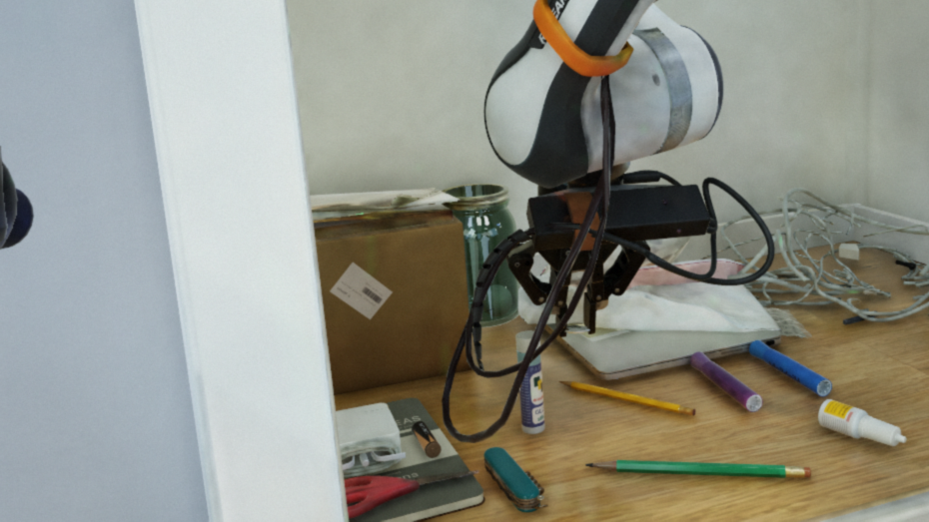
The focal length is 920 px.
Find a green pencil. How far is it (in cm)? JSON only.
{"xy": [730, 467], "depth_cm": 75.8}
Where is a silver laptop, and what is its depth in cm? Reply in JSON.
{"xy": [661, 351], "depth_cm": 98.6}
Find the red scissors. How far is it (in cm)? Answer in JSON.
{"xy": [392, 488], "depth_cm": 74.2}
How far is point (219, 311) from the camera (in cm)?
39.3
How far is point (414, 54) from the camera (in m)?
1.157
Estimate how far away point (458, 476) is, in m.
0.761
